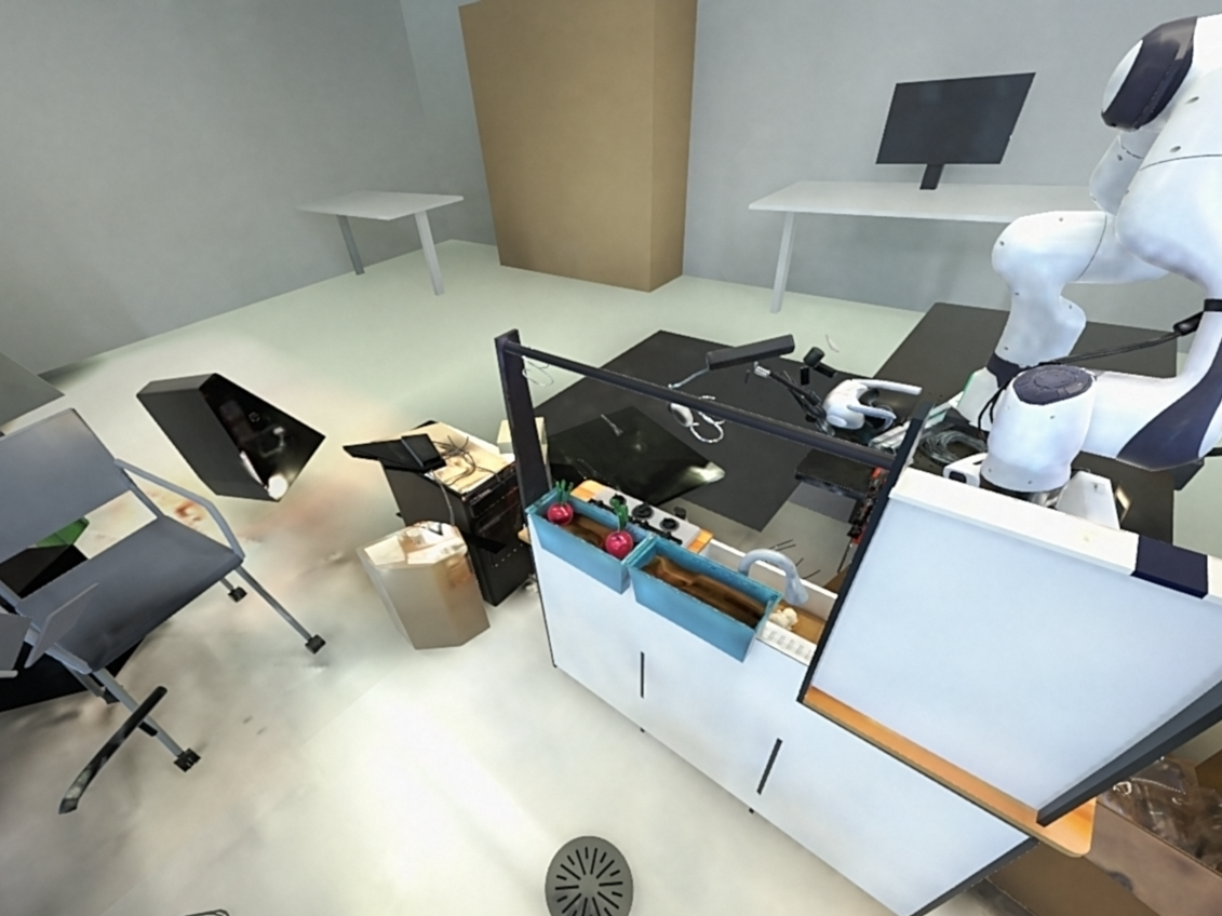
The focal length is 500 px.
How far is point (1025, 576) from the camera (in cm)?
57.1
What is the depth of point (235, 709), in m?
1.613
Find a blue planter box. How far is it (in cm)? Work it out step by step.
Pixel: (733, 627)
Opposite edges: (630, 558), (763, 629)
Apparent span = √((763 − 630)² + (629 − 558)²) = 151 px
Physical span ≈ 26.7 cm
Depth = focal length × physical span ÷ apparent span = 500 × 26.7 ÷ 151 = 88.4 cm
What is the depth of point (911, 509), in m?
0.617
